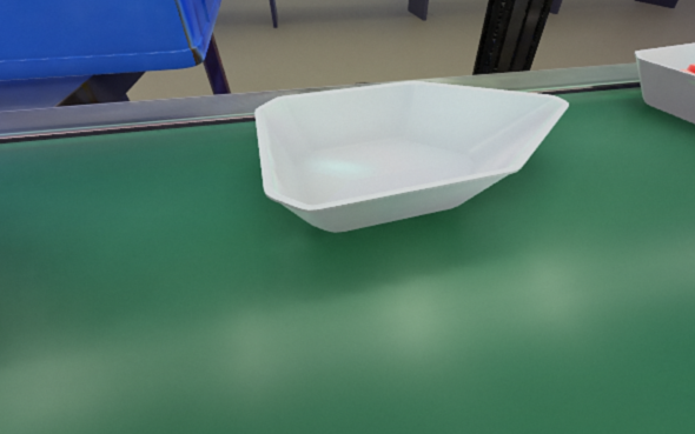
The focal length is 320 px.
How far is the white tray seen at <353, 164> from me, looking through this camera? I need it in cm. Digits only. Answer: 14.8
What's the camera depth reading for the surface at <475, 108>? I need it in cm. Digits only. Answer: 15.0
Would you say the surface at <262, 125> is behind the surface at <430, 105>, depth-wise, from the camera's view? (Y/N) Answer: N
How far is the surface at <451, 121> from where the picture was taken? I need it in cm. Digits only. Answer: 15.4
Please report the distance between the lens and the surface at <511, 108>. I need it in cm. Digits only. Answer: 14.5
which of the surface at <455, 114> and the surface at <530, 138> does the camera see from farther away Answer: surface at <455, 114>
